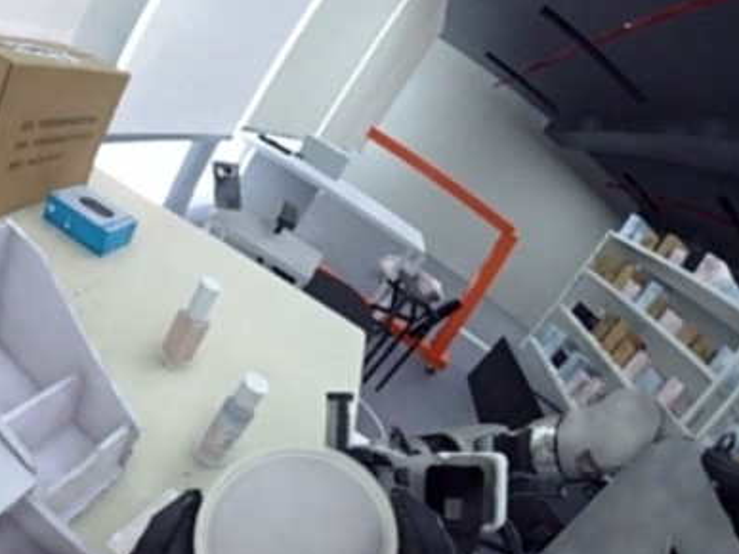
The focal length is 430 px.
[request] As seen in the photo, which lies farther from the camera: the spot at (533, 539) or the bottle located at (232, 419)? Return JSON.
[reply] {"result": "spot at (533, 539)"}
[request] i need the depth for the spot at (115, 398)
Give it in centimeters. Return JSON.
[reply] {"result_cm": 26.1}
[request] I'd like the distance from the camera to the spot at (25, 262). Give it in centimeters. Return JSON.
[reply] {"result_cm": 25.0}
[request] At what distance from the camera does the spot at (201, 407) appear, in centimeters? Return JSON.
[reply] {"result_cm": 40.6}
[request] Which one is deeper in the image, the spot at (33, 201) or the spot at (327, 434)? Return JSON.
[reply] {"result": "spot at (33, 201)"}
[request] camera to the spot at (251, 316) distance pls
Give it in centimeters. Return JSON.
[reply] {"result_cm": 62.2}
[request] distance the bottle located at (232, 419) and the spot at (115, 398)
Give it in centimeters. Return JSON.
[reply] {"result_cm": 10.1}
